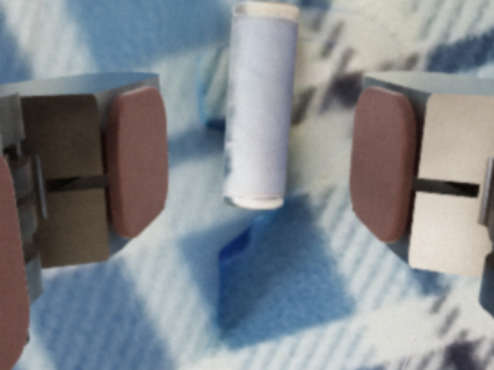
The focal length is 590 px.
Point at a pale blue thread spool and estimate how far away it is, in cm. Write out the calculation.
Location: (252, 111)
Endpoints: (252, 209), (266, 1)
Apparent size = √((266 − 252)² + (209 − 1)²) = 208 px
Real size ≈ 6.3 cm
Depth = focal length × real size / apparent size = 590 × 6.3 / 208 = 17.9 cm
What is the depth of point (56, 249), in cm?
11.4
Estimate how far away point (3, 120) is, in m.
0.09
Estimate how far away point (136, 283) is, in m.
0.22
